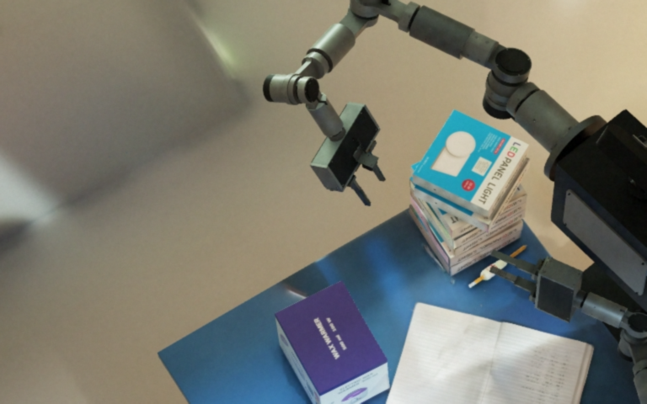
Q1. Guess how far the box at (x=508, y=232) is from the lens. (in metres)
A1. 4.31 meters

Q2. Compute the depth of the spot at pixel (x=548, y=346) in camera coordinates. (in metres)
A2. 4.24 meters

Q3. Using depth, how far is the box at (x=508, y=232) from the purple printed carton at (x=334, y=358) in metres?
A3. 0.50 meters

